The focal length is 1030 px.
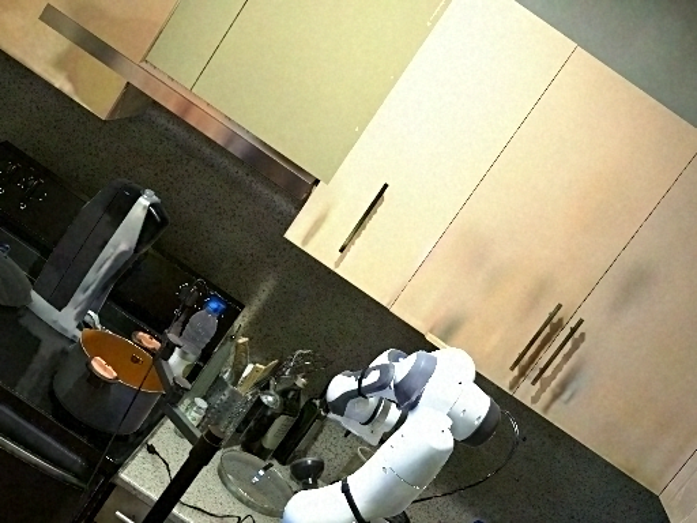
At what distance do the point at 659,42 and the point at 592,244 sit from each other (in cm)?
62.5

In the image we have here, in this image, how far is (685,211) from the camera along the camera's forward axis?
240.2cm

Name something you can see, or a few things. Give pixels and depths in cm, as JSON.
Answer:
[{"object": "soda maker", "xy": [79, 270], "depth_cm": 258.8}]

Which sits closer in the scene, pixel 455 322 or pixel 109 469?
pixel 109 469

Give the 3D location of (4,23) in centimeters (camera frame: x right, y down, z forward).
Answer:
(-82.0, -56.6, 246.0)

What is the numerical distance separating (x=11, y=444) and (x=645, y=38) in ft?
6.045

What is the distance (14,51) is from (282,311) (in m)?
0.967

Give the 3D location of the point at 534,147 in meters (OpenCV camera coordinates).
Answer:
(0.434, -0.266, 2.412)

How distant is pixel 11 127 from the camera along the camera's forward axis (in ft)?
9.294

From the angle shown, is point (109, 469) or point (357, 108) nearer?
point (109, 469)

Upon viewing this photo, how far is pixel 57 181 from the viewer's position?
108.00 inches

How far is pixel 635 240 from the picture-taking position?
2.426 meters

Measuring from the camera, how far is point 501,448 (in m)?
2.853

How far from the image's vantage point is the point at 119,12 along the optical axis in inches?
95.53

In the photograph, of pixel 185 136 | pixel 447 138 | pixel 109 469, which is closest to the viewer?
pixel 109 469

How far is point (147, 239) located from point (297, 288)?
460mm

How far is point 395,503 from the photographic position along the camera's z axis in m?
1.885

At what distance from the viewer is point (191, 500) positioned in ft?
7.886
